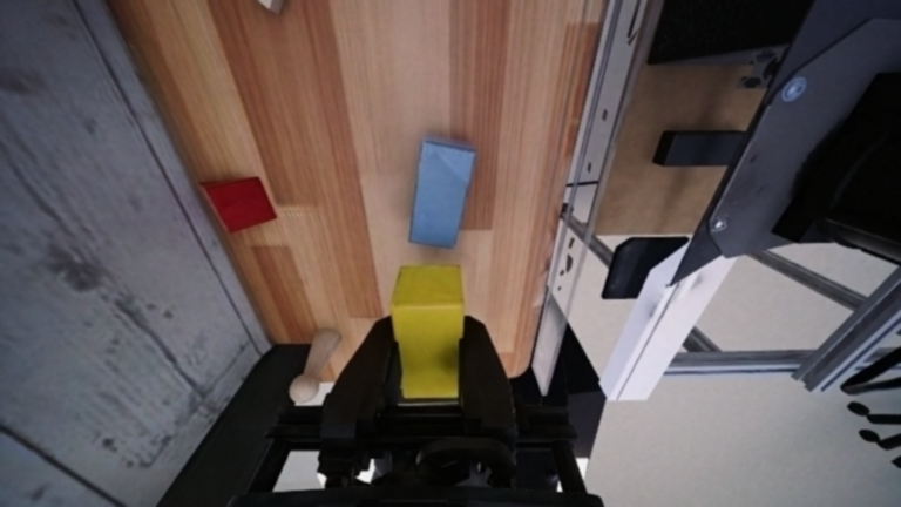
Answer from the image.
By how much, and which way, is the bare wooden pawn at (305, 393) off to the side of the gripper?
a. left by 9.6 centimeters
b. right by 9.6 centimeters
a. left by 9.6 centimeters
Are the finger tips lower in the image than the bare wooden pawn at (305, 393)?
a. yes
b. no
b. no
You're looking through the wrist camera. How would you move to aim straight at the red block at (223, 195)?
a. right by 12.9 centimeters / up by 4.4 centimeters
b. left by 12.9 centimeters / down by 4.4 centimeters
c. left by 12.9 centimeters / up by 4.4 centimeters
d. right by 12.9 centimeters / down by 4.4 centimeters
c. left by 12.9 centimeters / up by 4.4 centimeters
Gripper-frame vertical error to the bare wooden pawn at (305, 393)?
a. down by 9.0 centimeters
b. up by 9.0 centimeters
a. down by 9.0 centimeters
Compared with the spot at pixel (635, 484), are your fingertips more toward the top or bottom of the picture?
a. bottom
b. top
b. top
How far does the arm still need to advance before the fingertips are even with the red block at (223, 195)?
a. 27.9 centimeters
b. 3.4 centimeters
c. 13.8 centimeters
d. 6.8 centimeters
d. 6.8 centimeters
